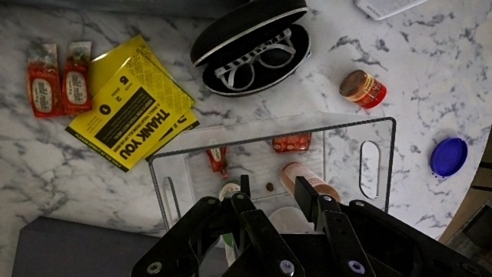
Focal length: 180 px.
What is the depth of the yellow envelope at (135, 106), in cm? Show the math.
Real size ~ 15.8 cm
Opposite edges: (93, 150), (169, 72)
Size in pixels = sqrt((169 - 93)**2 + (150 - 72)**2) = 109 px
Depth = focal length * real size / size in pixels = 180 * 15.8 / 109 = 26.1 cm
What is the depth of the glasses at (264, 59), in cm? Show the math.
Real size ~ 11.5 cm
Opposite edges: (223, 83), (292, 44)
Size in pixels = sqrt((292 - 223)**2 + (83 - 44)**2) = 79 px
Depth = focal length * real size / size in pixels = 180 * 11.5 / 79 = 26.2 cm
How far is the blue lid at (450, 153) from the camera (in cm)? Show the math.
Real size ~ 9.1 cm
Opposite edges: (433, 171), (464, 141)
Size in pixels = sqrt((464 - 433)**2 + (171 - 141)**2) = 43 px
Depth = focal length * real size / size in pixels = 180 * 9.1 / 43 = 38.1 cm
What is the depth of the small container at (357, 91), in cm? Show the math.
Real size ~ 5.6 cm
Opposite edges: (345, 77), (374, 98)
Size in pixels = sqrt((374 - 345)**2 + (98 - 77)**2) = 36 px
Depth = focal length * real size / size in pixels = 180 * 5.6 / 36 = 28.0 cm
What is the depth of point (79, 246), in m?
0.262
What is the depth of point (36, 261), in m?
0.255
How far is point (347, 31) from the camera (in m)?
0.290
